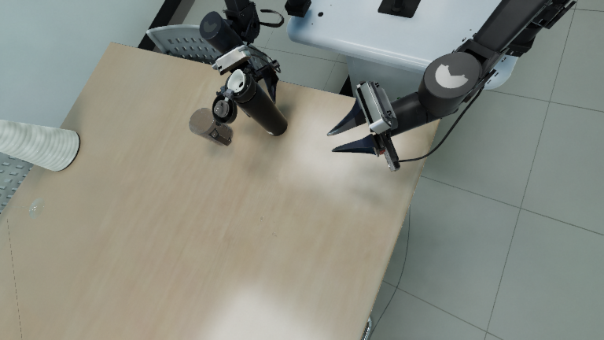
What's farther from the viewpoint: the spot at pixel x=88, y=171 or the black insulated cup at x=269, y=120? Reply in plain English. The spot at pixel x=88, y=171 is the more distant one.
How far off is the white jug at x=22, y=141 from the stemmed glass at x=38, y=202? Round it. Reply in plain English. ~24 centimetres
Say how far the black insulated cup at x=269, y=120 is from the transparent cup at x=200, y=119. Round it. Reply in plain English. Somewhere around 22 centimetres.
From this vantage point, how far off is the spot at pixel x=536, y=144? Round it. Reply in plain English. 109 centimetres from the camera.
